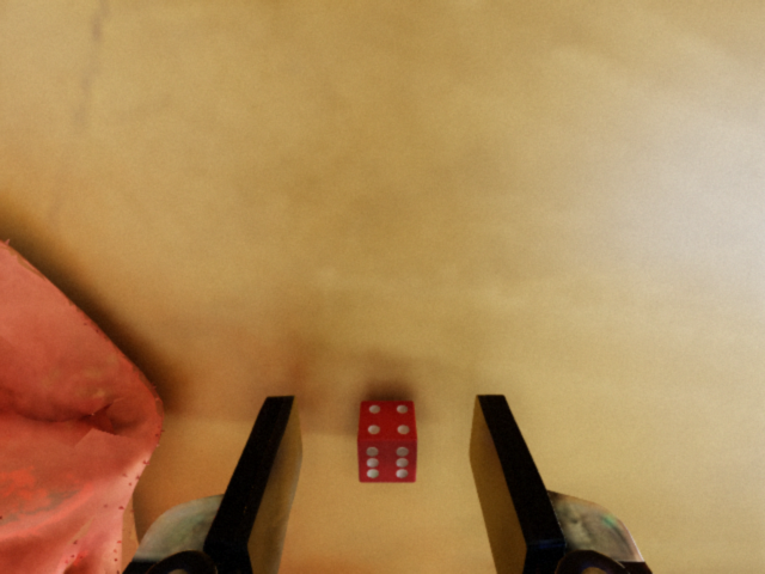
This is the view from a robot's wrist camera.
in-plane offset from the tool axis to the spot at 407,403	6 mm right, then 0 mm up
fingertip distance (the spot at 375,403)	6 mm
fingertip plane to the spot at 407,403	6 mm
